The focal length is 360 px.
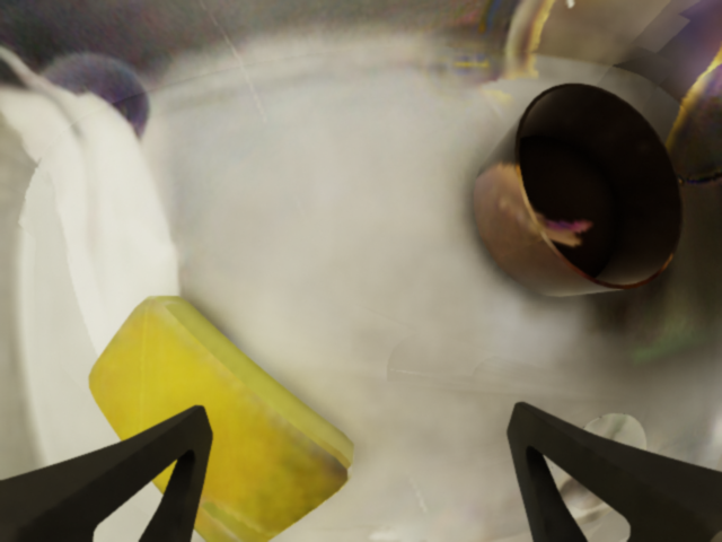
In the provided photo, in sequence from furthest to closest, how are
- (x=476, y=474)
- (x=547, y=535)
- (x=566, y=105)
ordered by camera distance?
(x=476, y=474) → (x=566, y=105) → (x=547, y=535)

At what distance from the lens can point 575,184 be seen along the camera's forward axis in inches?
5.46

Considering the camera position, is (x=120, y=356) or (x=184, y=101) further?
(x=184, y=101)

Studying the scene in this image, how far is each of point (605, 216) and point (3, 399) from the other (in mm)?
332

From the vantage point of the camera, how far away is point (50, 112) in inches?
5.05

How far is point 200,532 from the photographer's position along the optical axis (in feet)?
0.368

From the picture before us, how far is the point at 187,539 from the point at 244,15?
0.605ft

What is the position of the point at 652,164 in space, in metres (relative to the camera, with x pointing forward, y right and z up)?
(0.105, 0.118, 0.043)

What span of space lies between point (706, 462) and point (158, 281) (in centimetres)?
33.0

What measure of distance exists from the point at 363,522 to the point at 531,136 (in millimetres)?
193

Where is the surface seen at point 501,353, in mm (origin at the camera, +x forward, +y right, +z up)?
(140, 60, -35)

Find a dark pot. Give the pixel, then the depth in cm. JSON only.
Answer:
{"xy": [565, 194], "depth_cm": 13.9}

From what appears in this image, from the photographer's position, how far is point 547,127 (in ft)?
0.431

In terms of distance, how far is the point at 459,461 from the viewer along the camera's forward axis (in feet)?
0.449

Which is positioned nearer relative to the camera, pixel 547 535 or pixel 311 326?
pixel 547 535

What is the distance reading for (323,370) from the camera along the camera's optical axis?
142 mm

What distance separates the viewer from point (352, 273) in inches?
5.68

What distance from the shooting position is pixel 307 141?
14.8 centimetres
